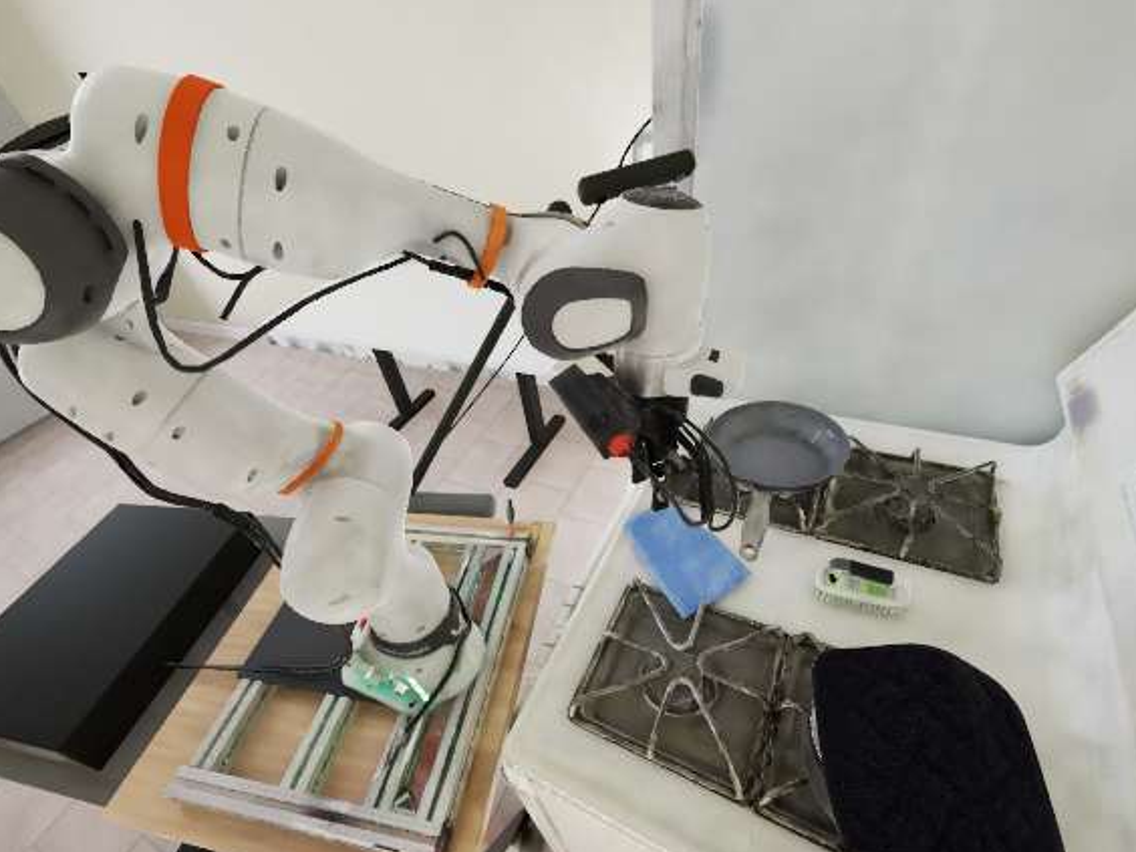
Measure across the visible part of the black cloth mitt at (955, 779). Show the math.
Physical size ≈ 17.3 cm
Edge pixels: (830, 800), (1041, 765)
Size in the image = √((1041 - 830)² + (800 - 765)²) = 214 px
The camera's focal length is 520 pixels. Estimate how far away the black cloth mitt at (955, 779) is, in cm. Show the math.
Depth = focal length · physical size / size in the image = 520 · 17.3 / 214 = 42.0 cm
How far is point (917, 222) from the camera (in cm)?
72.2
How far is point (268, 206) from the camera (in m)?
0.35
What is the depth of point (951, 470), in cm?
81.7
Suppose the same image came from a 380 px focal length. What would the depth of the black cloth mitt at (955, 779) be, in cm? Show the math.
Depth = focal length · physical size / size in the image = 380 · 17.3 / 214 = 30.7 cm
